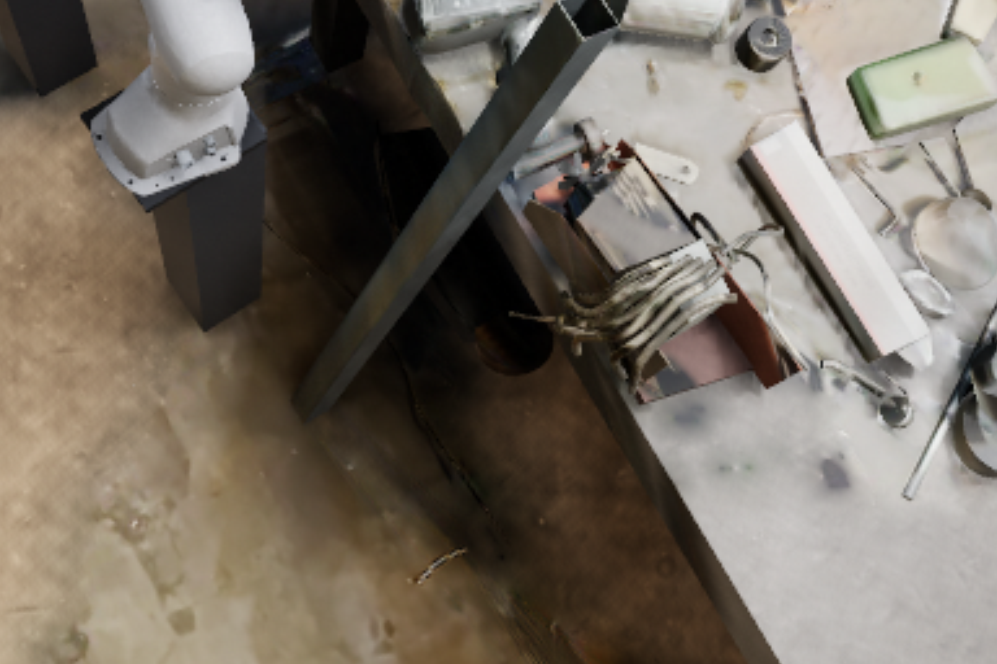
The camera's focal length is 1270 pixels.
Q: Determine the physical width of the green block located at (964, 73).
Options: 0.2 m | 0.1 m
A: 0.1 m
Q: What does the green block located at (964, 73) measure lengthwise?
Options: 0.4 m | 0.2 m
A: 0.2 m
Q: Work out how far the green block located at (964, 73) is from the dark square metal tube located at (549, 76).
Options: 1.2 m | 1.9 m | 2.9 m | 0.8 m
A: 0.8 m
